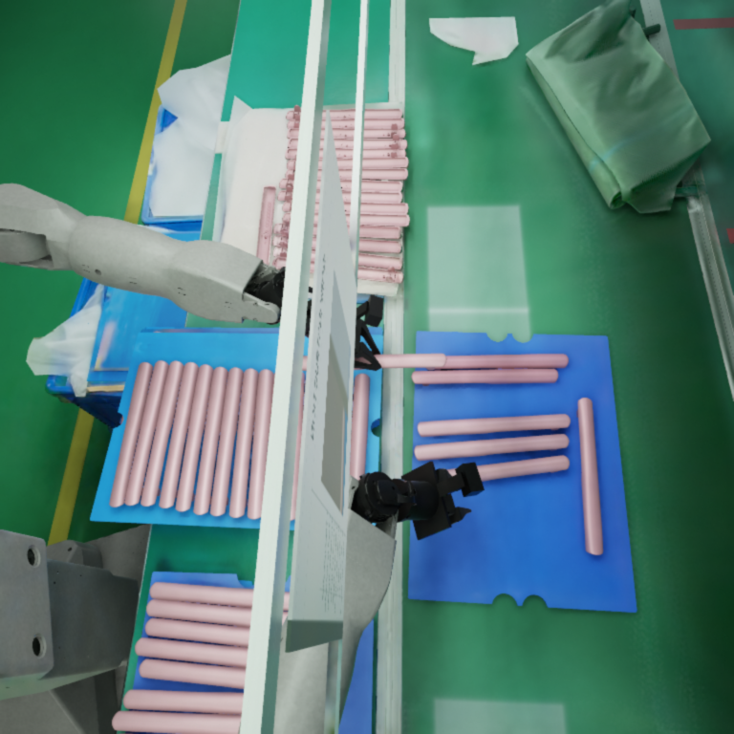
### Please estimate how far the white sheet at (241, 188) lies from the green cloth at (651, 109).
The Euclidean distance from the white sheet at (241, 188) to the green cloth at (651, 109) measures 91.7 cm.

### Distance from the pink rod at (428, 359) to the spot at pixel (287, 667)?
The distance from the spot at pixel (287, 667) to the pink rod at (428, 359) is 54.2 cm.

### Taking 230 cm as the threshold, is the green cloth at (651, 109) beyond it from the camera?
No.

